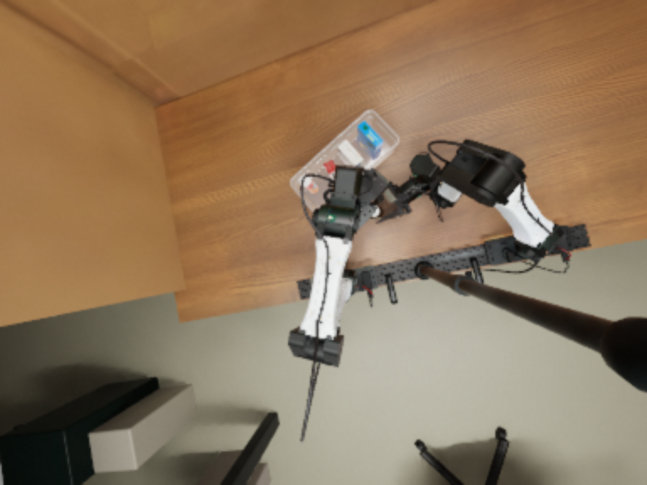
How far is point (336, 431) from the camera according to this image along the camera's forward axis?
5.796ft

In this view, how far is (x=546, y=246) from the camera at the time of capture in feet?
2.62

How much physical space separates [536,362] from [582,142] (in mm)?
1114

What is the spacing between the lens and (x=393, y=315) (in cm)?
173.7

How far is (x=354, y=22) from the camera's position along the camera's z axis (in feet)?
3.37

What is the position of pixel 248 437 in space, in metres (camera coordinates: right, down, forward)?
(-0.439, 1.113, 1.840)

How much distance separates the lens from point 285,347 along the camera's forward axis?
71.63 inches

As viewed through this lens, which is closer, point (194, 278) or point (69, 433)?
point (194, 278)

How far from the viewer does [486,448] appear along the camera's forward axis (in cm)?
165.9

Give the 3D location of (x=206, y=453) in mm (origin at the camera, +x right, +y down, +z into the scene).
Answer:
(-702, 1250, 1876)

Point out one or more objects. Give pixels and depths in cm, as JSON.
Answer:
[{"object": "blue box", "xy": [364, 133], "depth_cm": 92.5}]

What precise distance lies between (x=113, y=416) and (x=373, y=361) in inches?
53.56

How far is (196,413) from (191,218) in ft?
4.45

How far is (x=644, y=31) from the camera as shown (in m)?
0.94

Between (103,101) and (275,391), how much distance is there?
159.6 centimetres

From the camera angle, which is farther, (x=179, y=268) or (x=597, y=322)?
(x=179, y=268)

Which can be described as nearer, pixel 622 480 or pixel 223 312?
pixel 223 312

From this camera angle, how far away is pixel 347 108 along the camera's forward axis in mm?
1051
